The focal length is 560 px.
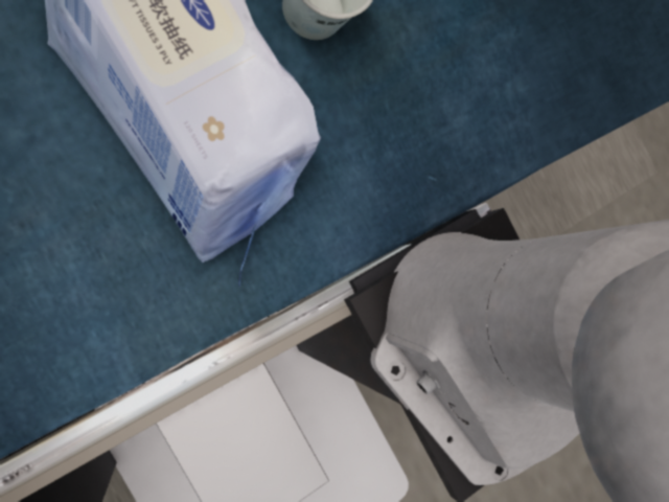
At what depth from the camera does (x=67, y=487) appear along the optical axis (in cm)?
67.5

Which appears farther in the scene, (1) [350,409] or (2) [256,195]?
(1) [350,409]

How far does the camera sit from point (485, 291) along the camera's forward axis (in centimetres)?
35.9

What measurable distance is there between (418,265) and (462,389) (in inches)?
4.29

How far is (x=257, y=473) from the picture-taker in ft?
1.56

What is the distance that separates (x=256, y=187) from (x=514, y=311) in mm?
206

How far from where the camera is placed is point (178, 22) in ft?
1.29

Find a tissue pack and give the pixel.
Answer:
(210,150)

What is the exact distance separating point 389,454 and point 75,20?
917 millimetres

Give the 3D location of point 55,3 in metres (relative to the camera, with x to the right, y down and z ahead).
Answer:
(-0.203, -0.180, 0.405)

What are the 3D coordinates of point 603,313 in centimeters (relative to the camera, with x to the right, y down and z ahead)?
(7.9, 1.8, 16.4)

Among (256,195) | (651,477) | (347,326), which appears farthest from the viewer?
(347,326)

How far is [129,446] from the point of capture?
3.108 ft

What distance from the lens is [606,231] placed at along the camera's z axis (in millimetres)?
298

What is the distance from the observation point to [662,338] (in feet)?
0.46

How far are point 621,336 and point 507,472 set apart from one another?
391 millimetres

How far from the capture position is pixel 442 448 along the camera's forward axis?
0.48 m

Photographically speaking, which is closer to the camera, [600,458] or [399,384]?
[600,458]
